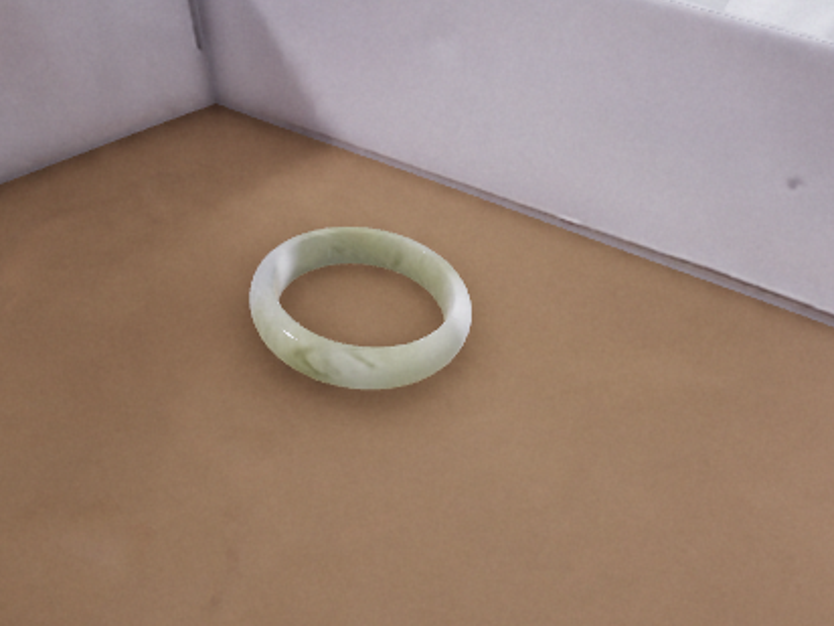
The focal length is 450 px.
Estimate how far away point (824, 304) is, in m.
0.22
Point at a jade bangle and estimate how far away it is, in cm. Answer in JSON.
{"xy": [292, 262], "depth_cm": 17.1}
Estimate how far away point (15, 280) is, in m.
0.16
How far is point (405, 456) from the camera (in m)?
0.14
